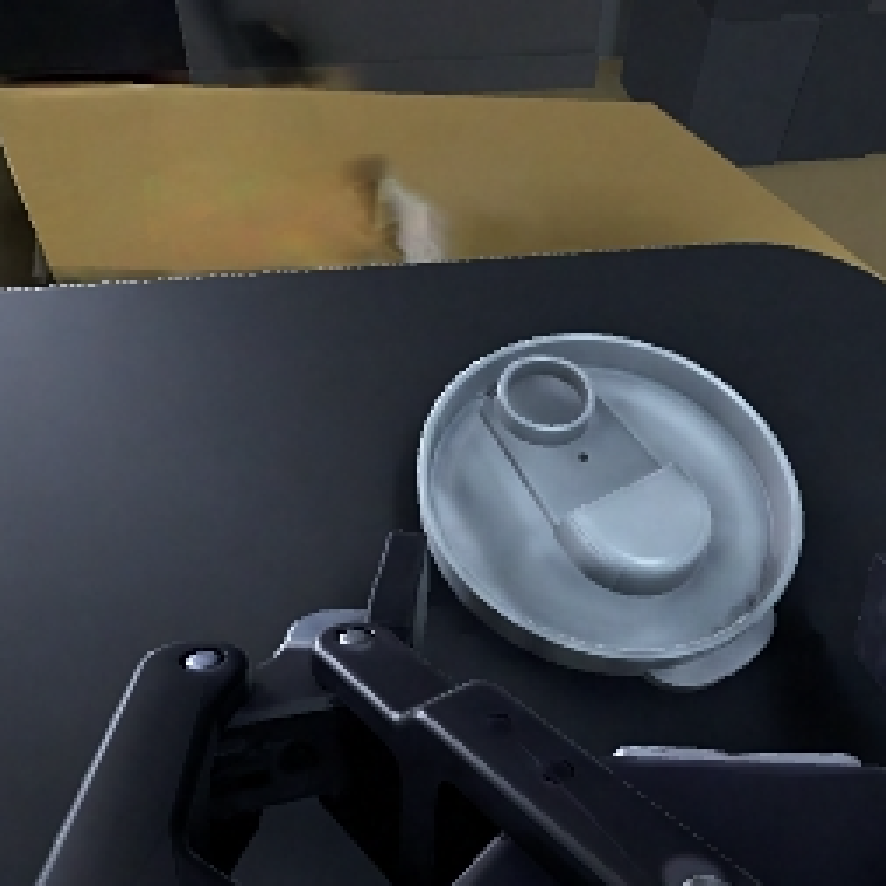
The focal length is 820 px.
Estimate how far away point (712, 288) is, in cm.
25.7
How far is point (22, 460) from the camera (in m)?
0.200
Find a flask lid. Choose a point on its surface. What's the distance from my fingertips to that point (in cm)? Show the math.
Where the fingertips would meet: at (633, 557), depth ≈ 17.2 cm
Flask lid: at (590, 530), depth ≈ 17.2 cm
Forward = object depth - fingertip depth = 17.2 - 17.2 = 0.0 cm
Right of the fingertips ≈ -0.9 cm
Down from the fingertips ≈ -0.6 cm
Distance = √(forward² + right² + down²) = √(0.0² + (-0.9)² + (-0.6)²) = 1.1 cm
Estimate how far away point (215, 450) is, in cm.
20.5
